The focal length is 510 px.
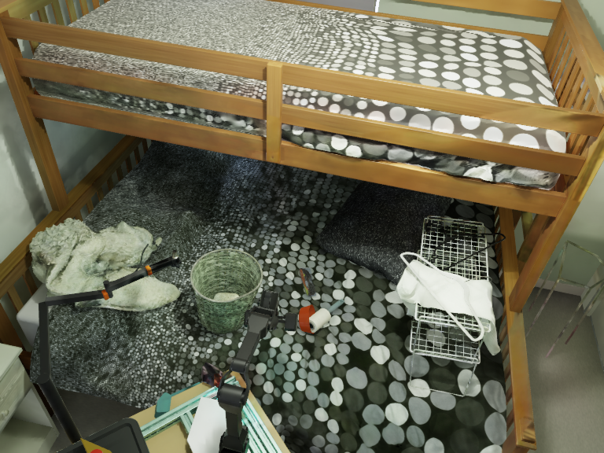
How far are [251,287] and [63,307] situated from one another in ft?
2.561

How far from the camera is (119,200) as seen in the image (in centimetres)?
260.5

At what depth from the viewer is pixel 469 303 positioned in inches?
69.70

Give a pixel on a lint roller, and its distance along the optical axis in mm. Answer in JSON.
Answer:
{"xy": [325, 316], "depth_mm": 2113}

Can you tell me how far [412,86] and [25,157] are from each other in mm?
1795

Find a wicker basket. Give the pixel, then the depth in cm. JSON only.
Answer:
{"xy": [220, 322], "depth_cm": 200.5}

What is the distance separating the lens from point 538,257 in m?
1.856

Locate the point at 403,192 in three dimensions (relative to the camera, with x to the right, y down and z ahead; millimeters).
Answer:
(507, -172, 2558)

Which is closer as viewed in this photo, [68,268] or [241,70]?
[241,70]

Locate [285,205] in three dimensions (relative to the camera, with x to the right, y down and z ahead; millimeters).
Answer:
(-89, -110, 2695)

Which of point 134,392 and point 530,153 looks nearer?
point 530,153

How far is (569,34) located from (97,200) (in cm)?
255.6

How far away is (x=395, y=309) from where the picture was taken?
2.205 metres

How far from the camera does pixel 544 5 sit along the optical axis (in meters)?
2.243

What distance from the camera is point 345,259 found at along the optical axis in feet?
7.905

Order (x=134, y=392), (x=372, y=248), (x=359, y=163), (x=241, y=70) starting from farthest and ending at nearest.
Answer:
(x=372, y=248)
(x=134, y=392)
(x=359, y=163)
(x=241, y=70)

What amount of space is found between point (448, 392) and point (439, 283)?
0.445m

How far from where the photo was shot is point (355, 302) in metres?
2.228

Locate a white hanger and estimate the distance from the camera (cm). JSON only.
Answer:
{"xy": [466, 289], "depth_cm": 181.7}

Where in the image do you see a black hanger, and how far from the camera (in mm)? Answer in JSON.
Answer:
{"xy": [444, 241], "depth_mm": 2028}

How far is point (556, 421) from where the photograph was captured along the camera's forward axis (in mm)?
2707

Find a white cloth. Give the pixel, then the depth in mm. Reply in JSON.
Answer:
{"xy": [443, 284], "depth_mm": 1836}
